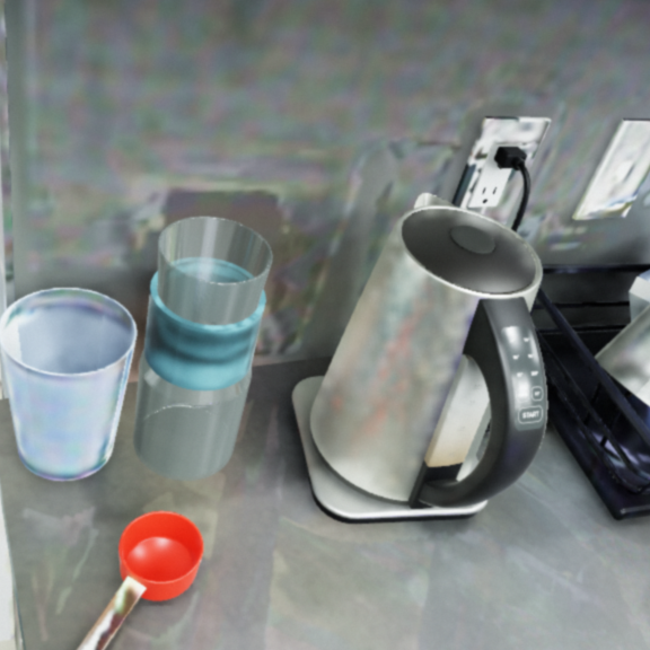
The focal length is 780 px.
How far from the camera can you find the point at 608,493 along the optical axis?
74.1 cm

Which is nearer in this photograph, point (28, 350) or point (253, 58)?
point (253, 58)

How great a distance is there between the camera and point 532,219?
2.642ft

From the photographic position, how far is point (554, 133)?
735 mm

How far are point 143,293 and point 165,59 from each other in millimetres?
208

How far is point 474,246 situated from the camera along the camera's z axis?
579 mm

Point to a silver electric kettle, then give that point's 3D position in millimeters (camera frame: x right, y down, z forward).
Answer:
(418, 435), at (74, 88, 622)

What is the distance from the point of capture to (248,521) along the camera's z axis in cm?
64.4

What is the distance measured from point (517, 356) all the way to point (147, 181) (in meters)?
0.303

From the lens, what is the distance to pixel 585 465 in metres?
0.768

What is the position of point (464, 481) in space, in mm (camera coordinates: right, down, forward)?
(105, 118, 590)

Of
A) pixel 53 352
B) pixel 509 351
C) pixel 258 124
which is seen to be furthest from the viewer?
pixel 53 352

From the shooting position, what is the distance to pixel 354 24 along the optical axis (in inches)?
22.71

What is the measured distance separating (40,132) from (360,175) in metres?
0.265

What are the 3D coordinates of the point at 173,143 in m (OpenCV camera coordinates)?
(-0.113, -0.135, 0.583)

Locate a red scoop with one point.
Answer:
(154, 544)

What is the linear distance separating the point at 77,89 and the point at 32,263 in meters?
0.147

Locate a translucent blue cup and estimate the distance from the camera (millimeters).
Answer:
(68, 357), 651 millimeters

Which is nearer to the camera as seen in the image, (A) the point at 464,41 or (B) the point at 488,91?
(A) the point at 464,41

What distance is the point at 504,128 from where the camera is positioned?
697 mm

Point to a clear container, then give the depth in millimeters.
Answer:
[170, 421], 613 millimeters
